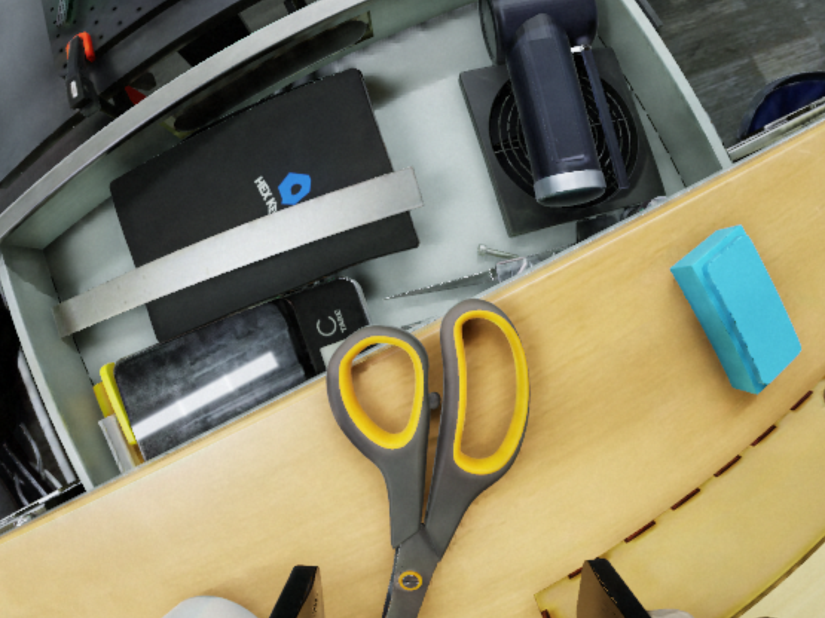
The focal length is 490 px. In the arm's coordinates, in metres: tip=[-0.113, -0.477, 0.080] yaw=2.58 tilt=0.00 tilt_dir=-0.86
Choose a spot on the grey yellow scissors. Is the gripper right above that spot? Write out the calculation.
Grey yellow scissors: at (406, 493)
Spot straight below the gripper: (444, 512)
Error right in the picture ≈ -0.015 m
Error up in the picture ≈ 0.008 m
Picture right, in the arm's axes = (cos(yaw), sin(yaw)) = (cos(2.58), sin(2.58)) = (-0.846, 0.533)
Picture up, in the arm's axes = (-sin(yaw), cos(yaw)) = (-0.533, -0.846)
Move = error right × picture right + error up × picture up = -0.015 × (-0.846, 0.533) + 0.008 × (-0.533, -0.846) = (0.008, -0.015) m
New position = tip + move = (-0.113, -0.477) + (0.008, -0.015) = (-0.105, -0.492) m
Distance to move = √(0.008² + (-0.015)²) = 0.017 m
Lined up (within 0.02 m)? 0.017 < 0.02, so yes
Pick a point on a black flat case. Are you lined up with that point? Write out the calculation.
Black flat case: at (299, 134)
Spot straight below the gripper: (444, 512)
Error right in the picture ≈ -0.087 m
Error up in the picture ≈ 0.191 m
Picture right, in the arm's axes = (cos(yaw), sin(yaw)) = (cos(2.58), sin(2.58)) = (-0.846, 0.533)
Picture up, in the arm's axes = (-sin(yaw), cos(yaw)) = (-0.533, -0.846)
Move = error right × picture right + error up × picture up = -0.087 × (-0.846, 0.533) + 0.191 × (-0.533, -0.846) = (-0.028, -0.208) m
New position = tip + move = (-0.113, -0.477) + (-0.028, -0.208) = (-0.141, -0.685) m
Distance to move = √((-0.028)² + (-0.208)²) = 0.210 m
Lined up (within 0.02 m)? 0.210 ≥ 0.02, so no
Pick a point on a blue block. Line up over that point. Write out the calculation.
Blue block: at (723, 308)
Spot straight below the gripper: (444, 512)
Error right in the picture ≈ 0.109 m
Error up in the picture ≈ 0.080 m
Picture right, in the arm's axes = (cos(yaw), sin(yaw)) = (cos(2.58), sin(2.58)) = (-0.846, 0.533)
Picture up, in the arm's axes = (-sin(yaw), cos(yaw)) = (-0.533, -0.846)
Move = error right × picture right + error up × picture up = 0.109 × (-0.846, 0.533) + 0.080 × (-0.533, -0.846) = (-0.135, -0.010) m
New position = tip + move = (-0.113, -0.477) + (-0.135, -0.010) = (-0.248, -0.487) m
Distance to move = √((-0.135)² + (-0.010)²) = 0.135 m
Already lined up (within 0.02 m)? 0.135 ≥ 0.02, so no
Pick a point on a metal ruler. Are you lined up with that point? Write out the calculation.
Metal ruler: at (155, 281)
Spot straight below the gripper: (444, 512)
Error right in the picture ≈ -0.195 m
Error up in the picture ≈ 0.098 m
Picture right, in the arm's axes = (cos(yaw), sin(yaw)) = (cos(2.58), sin(2.58)) = (-0.846, 0.533)
Picture up, in the arm's axes = (-sin(yaw), cos(yaw)) = (-0.533, -0.846)
Move = error right × picture right + error up × picture up = -0.195 × (-0.846, 0.533) + 0.098 × (-0.533, -0.846) = (0.113, -0.187) m
New position = tip + move = (-0.113, -0.477) + (0.113, -0.187) = (0.000, -0.664) m
Distance to move = √(0.113² + (-0.187)²) = 0.218 m
Lined up (within 0.02 m)? 0.218 ≥ 0.02, so no
